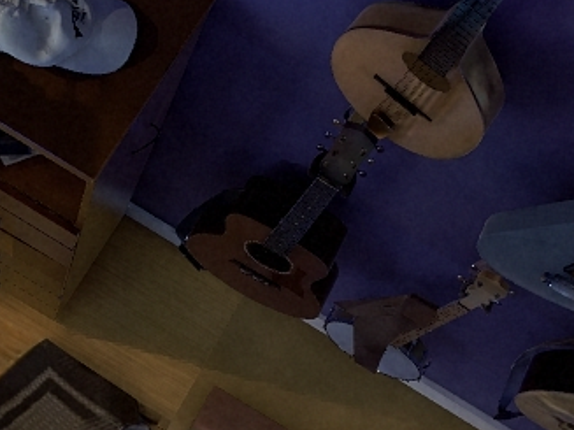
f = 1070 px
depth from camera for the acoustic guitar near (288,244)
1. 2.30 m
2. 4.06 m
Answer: 1
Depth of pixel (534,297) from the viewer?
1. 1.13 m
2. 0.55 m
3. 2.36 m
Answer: 3
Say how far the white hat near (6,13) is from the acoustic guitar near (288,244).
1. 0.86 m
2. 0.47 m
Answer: 1
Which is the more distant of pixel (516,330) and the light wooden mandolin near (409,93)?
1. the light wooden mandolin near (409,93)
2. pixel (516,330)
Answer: 2
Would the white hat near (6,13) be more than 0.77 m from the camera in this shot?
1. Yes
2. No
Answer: 1
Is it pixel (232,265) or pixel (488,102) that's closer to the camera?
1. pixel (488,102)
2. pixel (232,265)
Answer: 1
